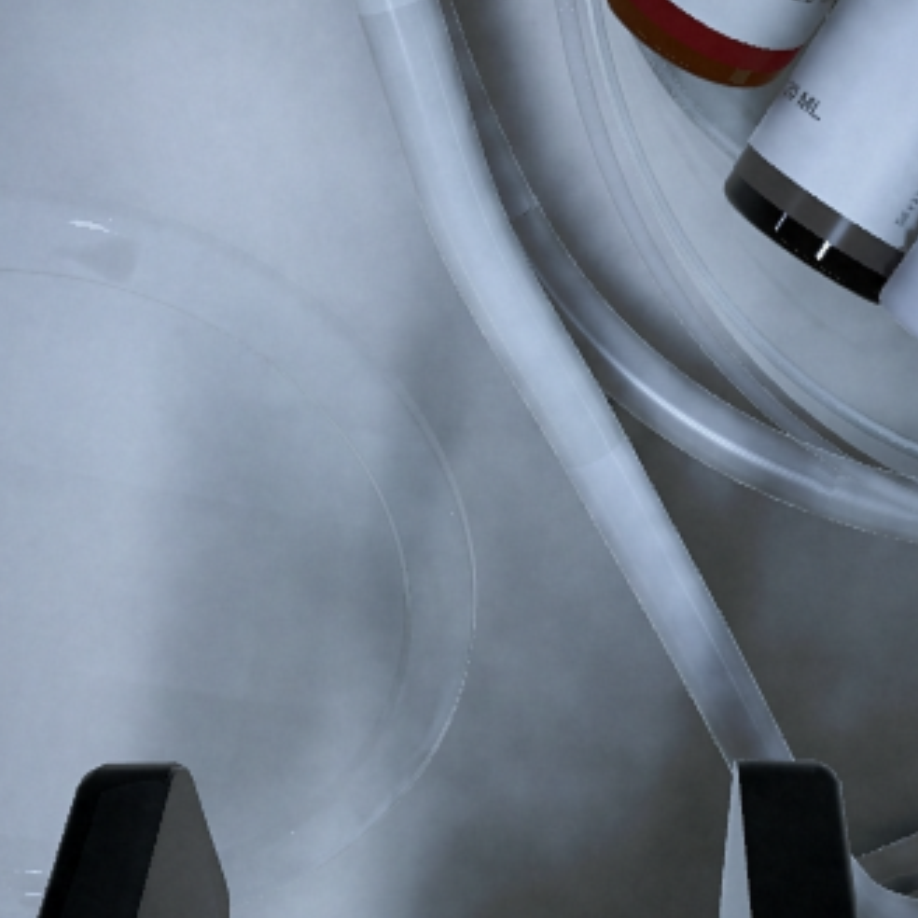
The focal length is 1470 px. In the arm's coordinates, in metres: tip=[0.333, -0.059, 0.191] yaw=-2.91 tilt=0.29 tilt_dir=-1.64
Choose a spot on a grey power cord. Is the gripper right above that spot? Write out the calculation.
Grey power cord: pixel (465, 166)
Where the gripper would land: (461, 335)
Gap right in the image ≈ 0.002 m
Gap up in the image ≈ 0.033 m
Image right, in the arm's axes = (cos(yaw), sin(yaw)) = (cos(-2.91), sin(-2.91)) = (-0.973, -0.230)
Image up, in the arm's axes = (-sin(yaw), cos(yaw)) = (0.230, -0.973)
Move = gap right · image right + gap up · image up = 0.002 · (-0.973, -0.230) + 0.033 · (0.230, -0.973) = (0.006, -0.033) m
New position = tip + move = (0.333, -0.059) + (0.006, -0.033) = (0.339, -0.092) m
Length of the move = √(0.006² + (-0.033)²) = 0.034 m
Lined up (within 0.02 m)? 0.034 ≥ 0.02, so no
